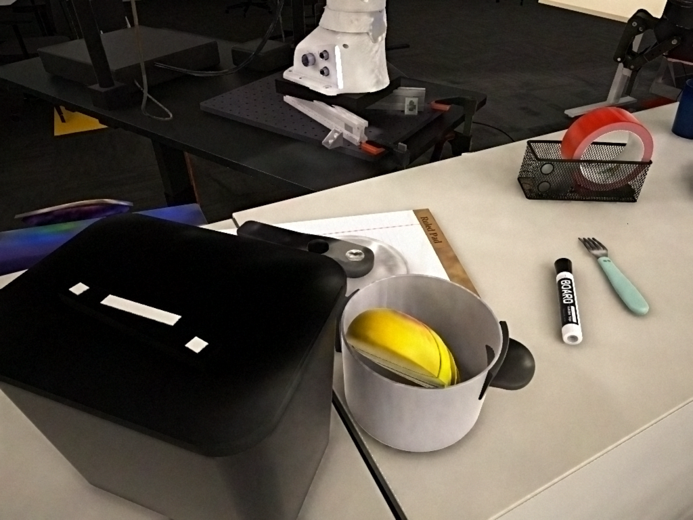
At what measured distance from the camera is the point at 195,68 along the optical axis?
4.131 feet

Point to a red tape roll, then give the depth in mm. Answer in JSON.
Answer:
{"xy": [604, 117], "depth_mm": 606}

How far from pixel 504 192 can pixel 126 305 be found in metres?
0.556

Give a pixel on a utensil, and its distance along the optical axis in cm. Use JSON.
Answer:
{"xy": [631, 298], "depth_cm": 48.8}

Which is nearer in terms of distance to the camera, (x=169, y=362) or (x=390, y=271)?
(x=169, y=362)

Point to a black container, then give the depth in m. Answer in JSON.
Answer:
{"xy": [71, 332], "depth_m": 0.246}

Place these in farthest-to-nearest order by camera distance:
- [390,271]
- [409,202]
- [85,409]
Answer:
[409,202] → [390,271] → [85,409]

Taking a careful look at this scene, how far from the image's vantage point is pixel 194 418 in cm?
20.7

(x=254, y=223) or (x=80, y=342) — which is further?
(x=254, y=223)

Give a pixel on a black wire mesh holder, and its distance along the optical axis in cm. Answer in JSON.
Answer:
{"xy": [602, 160], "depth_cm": 61.7}

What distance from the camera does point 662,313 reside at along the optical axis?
0.485 m

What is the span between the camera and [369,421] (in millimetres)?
360

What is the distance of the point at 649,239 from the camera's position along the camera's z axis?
23.08 inches

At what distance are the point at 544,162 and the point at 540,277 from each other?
18.3 centimetres

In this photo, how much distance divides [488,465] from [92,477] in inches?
11.15

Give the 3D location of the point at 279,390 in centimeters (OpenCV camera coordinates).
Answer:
(-3.1, 6.0, 21.9)

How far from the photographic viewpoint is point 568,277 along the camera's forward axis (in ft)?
1.648

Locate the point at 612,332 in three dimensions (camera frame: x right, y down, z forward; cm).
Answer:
(26.0, 7.0, 46.5)

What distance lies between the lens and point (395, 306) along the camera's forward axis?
1.382ft

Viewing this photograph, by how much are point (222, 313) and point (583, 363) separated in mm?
341

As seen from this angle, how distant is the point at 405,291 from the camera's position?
41.2cm
